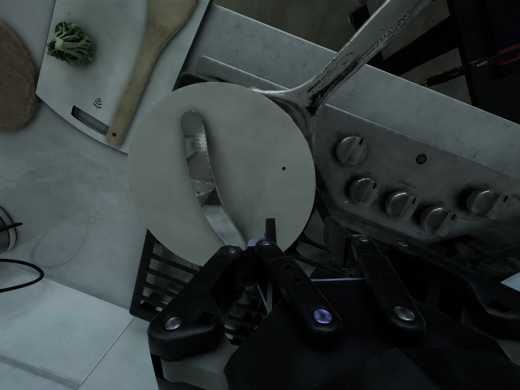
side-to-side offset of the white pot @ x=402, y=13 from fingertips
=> 3.2 in to the right
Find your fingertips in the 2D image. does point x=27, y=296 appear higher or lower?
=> Lower
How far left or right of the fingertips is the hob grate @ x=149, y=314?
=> 9.8 in to the left
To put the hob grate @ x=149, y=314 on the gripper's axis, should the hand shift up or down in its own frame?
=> Down
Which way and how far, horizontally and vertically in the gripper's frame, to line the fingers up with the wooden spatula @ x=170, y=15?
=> 6.0 in to the left, 9.1 in up
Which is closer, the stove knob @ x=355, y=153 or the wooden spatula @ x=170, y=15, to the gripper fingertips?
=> The stove knob
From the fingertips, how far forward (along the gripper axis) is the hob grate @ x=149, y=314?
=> 8.6 in
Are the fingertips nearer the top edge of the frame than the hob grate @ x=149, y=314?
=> Yes
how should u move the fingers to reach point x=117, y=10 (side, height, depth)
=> 9.3 in to the left, 9.6 in up, 9.7 in forward
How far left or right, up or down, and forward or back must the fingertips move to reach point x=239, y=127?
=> 1.9 in to the left, 2.9 in up, 2.6 in forward
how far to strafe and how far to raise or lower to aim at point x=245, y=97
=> 1.6 in to the left, 4.0 in up
